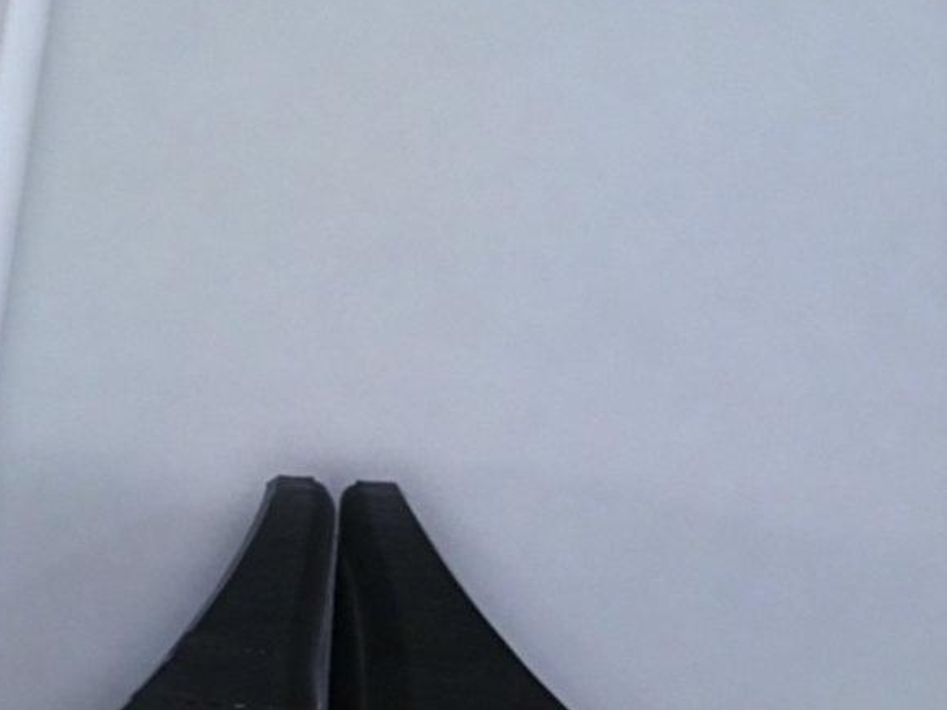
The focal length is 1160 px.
the surface at x=799, y=118 distance along gripper axis: 2 inches
gap fingertips the surface at x=660, y=227: 2 inches
distance, fingertips to the surface at x=280, y=359: 1 inch
required lateral move for the surface at x=799, y=118: Right
